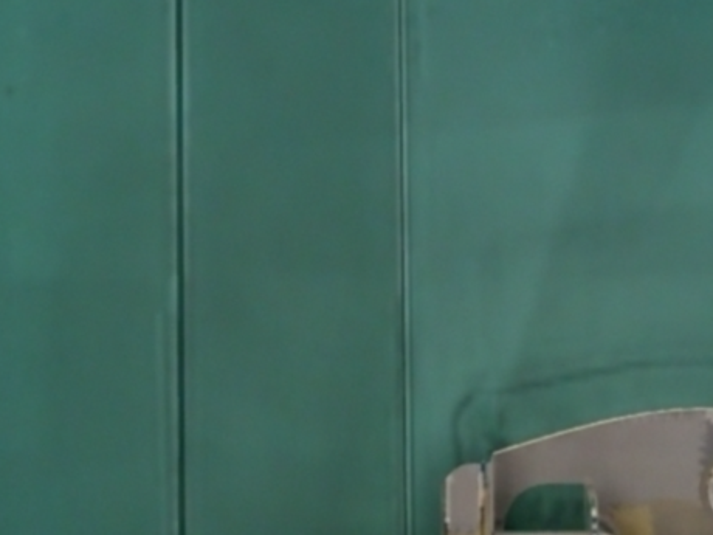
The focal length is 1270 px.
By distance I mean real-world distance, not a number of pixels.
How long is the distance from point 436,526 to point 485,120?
0.03 metres

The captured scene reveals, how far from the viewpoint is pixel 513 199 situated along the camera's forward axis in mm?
104

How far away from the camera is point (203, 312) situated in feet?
0.35

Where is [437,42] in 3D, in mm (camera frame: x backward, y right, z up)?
(-105, 7, 19)

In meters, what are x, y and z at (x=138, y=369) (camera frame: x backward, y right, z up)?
(-0.106, -0.017, -0.008)

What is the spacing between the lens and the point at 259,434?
0.346ft

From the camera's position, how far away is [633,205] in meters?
0.10

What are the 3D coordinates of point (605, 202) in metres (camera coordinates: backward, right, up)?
(-0.103, 0.020, 0.005)

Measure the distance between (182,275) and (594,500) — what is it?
3.8 cm

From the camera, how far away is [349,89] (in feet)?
0.34

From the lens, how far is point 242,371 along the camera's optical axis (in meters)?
0.11

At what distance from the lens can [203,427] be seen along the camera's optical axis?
0.348 feet

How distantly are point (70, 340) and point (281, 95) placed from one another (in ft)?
0.09

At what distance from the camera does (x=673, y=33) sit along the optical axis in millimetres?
103

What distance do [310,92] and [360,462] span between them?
31 millimetres

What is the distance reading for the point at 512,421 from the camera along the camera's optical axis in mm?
104
